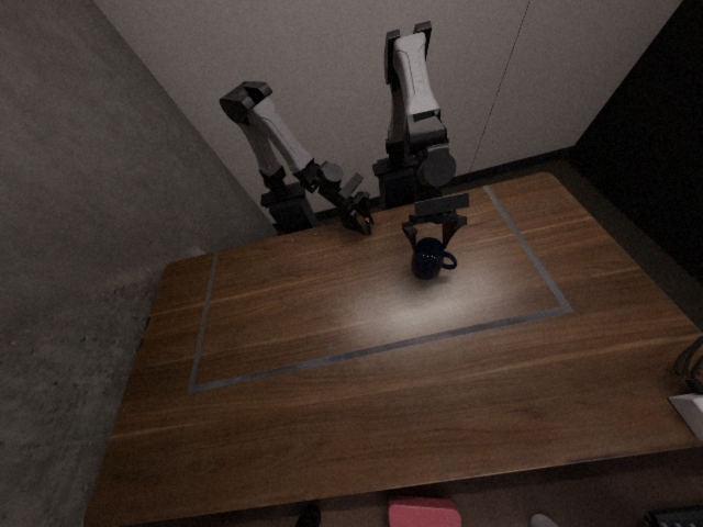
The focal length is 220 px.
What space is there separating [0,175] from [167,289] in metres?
0.450

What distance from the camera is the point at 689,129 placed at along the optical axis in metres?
1.157

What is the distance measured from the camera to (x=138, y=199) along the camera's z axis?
0.822 metres

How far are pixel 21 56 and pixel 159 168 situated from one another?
387mm

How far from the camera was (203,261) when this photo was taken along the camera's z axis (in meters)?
0.843

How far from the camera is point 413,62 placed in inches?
17.42

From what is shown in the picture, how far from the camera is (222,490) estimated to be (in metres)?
0.494

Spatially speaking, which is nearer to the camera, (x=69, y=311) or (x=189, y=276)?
(x=69, y=311)

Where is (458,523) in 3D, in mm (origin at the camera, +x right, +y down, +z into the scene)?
(224, 544, 452)

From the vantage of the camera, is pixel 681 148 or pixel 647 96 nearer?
pixel 681 148

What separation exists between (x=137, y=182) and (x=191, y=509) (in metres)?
1.041

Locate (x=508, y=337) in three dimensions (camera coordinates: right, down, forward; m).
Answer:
(0.389, 0.184, 0.537)

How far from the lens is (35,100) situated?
600 mm

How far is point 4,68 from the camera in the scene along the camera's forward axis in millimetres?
556

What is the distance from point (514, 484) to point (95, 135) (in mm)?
1566

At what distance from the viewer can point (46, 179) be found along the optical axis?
0.588 metres

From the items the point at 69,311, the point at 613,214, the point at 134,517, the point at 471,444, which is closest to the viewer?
the point at 471,444

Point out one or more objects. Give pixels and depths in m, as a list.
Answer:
- dark blue cup [421,262]: 0.559 m
